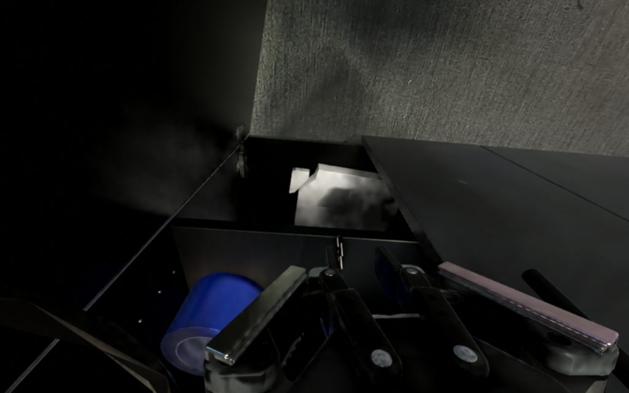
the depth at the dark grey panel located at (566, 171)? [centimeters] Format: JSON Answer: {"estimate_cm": 47.9}
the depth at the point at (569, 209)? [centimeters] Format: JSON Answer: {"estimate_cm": 33.3}
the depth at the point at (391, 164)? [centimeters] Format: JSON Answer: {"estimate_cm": 43.1}
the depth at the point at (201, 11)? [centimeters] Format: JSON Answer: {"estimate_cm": 22.8}
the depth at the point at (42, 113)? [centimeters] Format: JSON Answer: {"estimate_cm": 11.0}
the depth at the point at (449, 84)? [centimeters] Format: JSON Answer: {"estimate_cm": 62.7}
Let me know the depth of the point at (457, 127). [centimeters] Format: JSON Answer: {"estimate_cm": 68.4}
